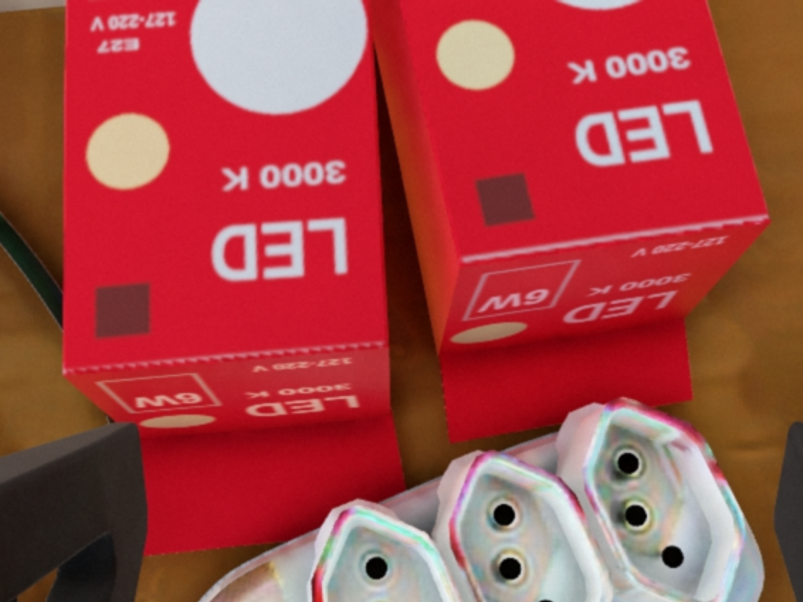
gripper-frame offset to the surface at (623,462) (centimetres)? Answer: Right 3.6 centimetres, then down 3.9 centimetres, then forward 6.9 centimetres
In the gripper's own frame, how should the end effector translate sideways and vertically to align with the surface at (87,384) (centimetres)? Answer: Left 6.1 centimetres, then down 1.7 centimetres
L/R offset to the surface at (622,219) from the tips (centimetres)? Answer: Right 3.3 centimetres
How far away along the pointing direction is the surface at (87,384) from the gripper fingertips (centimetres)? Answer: Roughly 5.8 centimetres
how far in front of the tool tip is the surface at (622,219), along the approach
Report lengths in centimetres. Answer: Roughly 7.2 centimetres
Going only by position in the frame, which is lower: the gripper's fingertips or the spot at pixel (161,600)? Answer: The spot at pixel (161,600)
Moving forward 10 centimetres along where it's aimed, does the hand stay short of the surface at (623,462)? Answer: No
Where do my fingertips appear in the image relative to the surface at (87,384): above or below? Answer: Below
